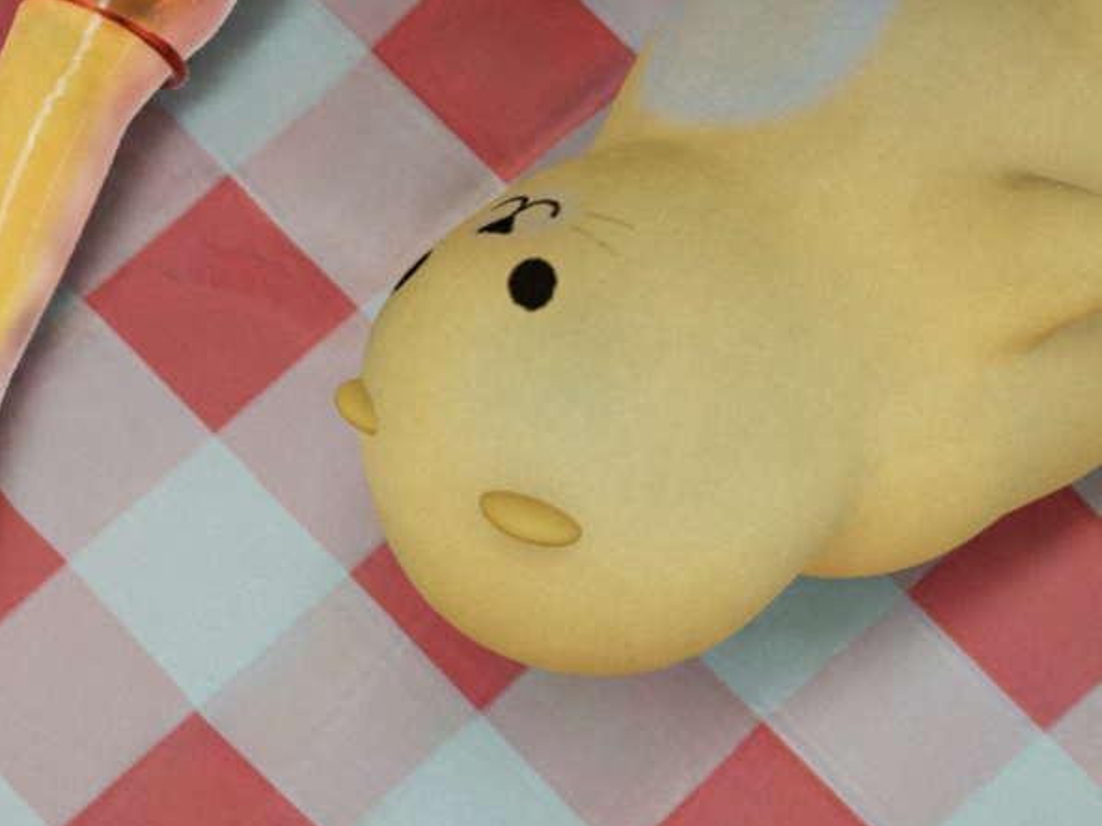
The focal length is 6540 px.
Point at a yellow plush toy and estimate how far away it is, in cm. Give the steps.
Location: (782, 196)
Edges: (663, 21), (889, 572)
Apparent size = √((889 - 663)² + (572 - 21)²) = 596 px
Real size ≈ 11.7 cm
Distance = focal length × real size / apparent size = 6540 × 11.7 / 596 = 128.4 cm
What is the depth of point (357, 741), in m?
1.320
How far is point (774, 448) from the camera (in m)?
1.209
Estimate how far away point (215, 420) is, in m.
1.343
